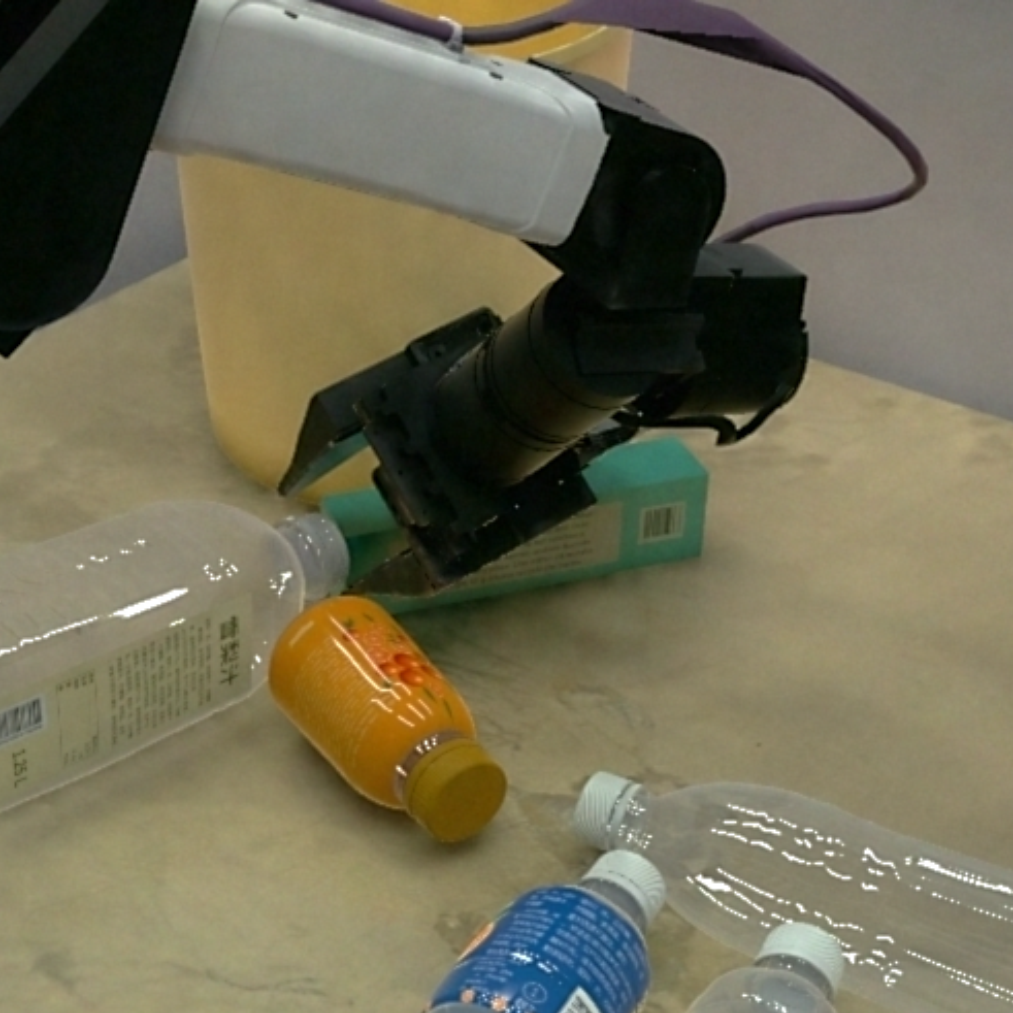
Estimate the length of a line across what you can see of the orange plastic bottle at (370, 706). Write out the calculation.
True span ~ 5.9 cm
Edges: (321, 752), (424, 656)
Apparent span = sqrt((424 - 321)**2 + (752 - 656)**2) = 141 px
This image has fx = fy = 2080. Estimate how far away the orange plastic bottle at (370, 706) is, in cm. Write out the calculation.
Depth = focal length * true span / apparent span = 2080 * 5.9 / 141 = 87.0 cm
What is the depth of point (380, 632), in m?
0.881
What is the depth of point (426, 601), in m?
1.004
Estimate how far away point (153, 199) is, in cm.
135.0
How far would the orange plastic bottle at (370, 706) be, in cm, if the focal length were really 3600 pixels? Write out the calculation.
Depth = focal length * true span / apparent span = 3600 * 5.9 / 141 = 150.6 cm
